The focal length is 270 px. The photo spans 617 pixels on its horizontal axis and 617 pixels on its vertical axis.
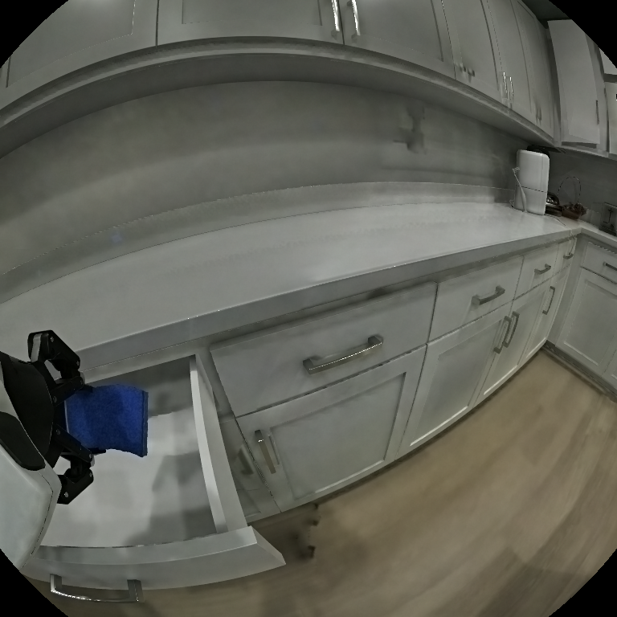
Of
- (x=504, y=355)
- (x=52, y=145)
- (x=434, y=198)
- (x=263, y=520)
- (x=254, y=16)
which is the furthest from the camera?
(x=434, y=198)

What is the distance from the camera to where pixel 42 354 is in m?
0.14

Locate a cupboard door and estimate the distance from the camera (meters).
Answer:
[365, 418], 0.673 meters

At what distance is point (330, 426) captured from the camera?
626mm

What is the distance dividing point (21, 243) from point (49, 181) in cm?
26.0

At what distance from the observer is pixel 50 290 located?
1.875ft

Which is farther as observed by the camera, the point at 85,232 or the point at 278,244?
the point at 85,232

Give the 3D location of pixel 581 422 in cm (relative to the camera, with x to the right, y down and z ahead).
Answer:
(154.7, 64.5, 86.0)

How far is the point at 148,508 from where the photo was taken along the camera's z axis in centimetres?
27.4

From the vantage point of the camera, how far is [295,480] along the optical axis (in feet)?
2.27

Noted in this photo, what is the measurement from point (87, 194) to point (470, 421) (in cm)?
190.2

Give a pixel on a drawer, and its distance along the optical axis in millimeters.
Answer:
(281, 360), 460 millimeters

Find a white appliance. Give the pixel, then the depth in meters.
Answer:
(531, 186), 1.078 meters

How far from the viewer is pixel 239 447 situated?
20.48 inches

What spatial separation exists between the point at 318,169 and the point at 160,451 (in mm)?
1022

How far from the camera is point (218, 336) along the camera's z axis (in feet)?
1.35

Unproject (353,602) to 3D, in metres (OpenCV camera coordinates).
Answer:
(0.150, 0.972, 0.493)

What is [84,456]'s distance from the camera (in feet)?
0.50

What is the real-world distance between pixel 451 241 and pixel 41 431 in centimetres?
74.6
